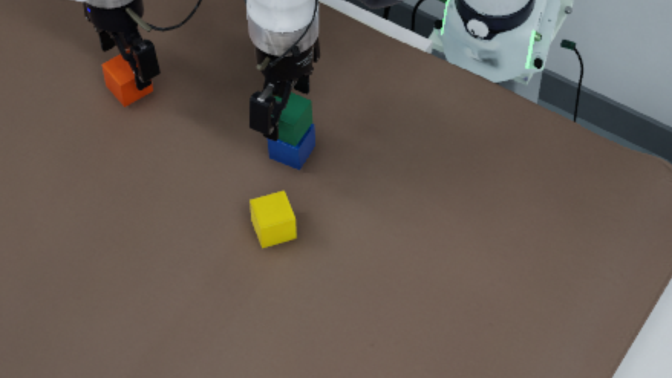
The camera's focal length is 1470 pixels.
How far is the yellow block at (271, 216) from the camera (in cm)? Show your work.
Physical size ≈ 6.6 cm
Edges: (266, 196), (280, 243)
Size in the image = sqrt((280 - 266)^2 + (243 - 196)^2) = 49 px
Depth = focal length * physical size / size in the image = 1470 * 6.6 / 49 = 198.0 cm
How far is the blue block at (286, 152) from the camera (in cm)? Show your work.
Physical size ≈ 6.6 cm
Edges: (269, 158), (314, 143)
Size in the image = sqrt((314 - 269)^2 + (158 - 143)^2) = 47 px
Depth = focal length * physical size / size in the image = 1470 * 6.6 / 47 = 206.4 cm
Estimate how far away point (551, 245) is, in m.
1.979
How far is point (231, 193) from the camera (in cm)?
201.4
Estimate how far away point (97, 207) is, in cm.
199.7
